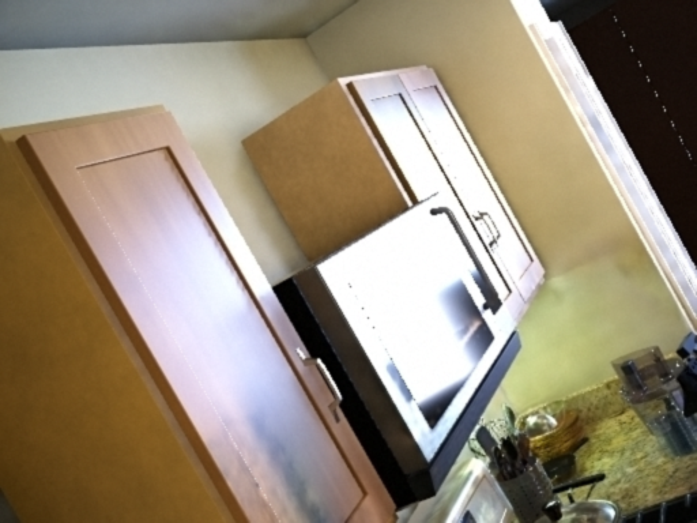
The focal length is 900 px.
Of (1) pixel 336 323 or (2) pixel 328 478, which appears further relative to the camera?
(1) pixel 336 323

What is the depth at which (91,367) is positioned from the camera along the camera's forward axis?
112.6cm

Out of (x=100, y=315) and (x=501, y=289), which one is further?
(x=501, y=289)

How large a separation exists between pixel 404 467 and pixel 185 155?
0.599 meters

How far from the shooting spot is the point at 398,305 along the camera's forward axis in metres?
1.598

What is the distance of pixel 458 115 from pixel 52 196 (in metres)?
1.874

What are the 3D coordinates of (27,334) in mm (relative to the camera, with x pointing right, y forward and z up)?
(-409, 1150, -93)

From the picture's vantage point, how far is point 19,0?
1.495 metres

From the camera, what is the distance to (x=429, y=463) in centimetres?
143.0

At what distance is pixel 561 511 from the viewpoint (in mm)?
2047

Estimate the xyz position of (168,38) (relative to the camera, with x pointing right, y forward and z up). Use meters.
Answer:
(-0.428, 2.139, 0.528)

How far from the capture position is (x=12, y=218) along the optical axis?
1.114 meters

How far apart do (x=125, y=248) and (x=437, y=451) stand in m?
0.640

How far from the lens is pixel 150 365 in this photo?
3.650 feet

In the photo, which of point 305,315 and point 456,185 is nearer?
point 305,315

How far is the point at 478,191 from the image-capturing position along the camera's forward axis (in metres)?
2.640

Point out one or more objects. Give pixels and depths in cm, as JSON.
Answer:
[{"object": "round brown tableware", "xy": [573, 432], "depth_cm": 273.2}, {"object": "kitchen cabinet", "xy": [459, 145], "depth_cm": 269.2}, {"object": "microwave", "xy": [409, 372], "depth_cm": 151.3}, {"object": "dark utensils", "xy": [511, 456], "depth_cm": 220.0}]

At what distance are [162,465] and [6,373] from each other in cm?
24.8
